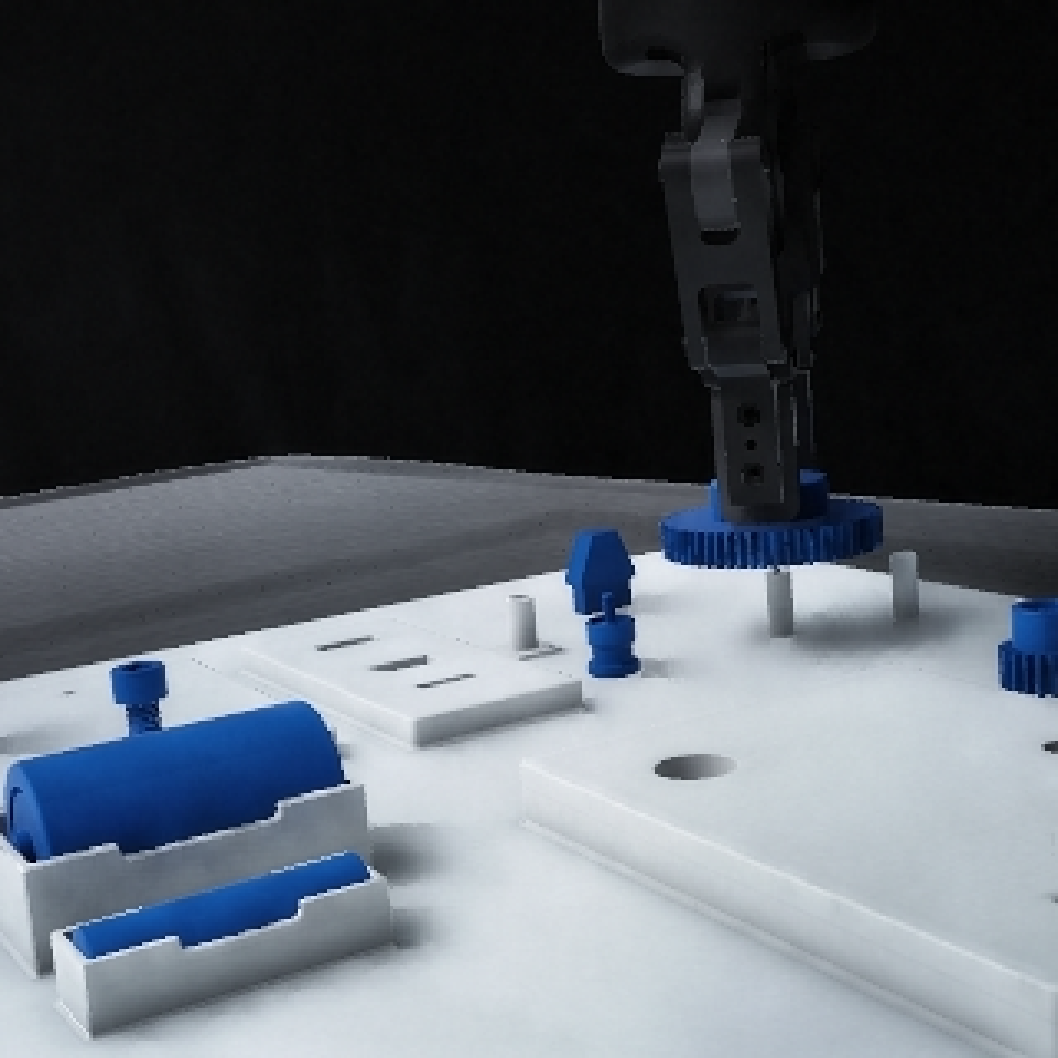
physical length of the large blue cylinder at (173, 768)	63mm
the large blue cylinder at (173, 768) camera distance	323mm
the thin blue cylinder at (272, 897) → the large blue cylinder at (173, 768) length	39mm
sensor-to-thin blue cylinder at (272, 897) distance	297mm
